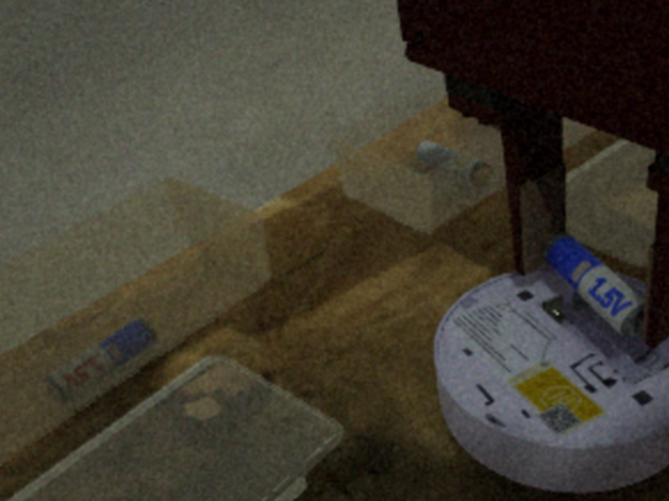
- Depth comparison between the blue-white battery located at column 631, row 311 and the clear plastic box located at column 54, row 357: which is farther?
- the clear plastic box
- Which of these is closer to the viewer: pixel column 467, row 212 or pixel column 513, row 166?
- pixel column 513, row 166
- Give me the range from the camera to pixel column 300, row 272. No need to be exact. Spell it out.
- sixteen inches
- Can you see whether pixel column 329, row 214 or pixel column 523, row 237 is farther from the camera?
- pixel column 329, row 214
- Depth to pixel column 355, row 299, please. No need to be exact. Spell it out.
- fifteen inches
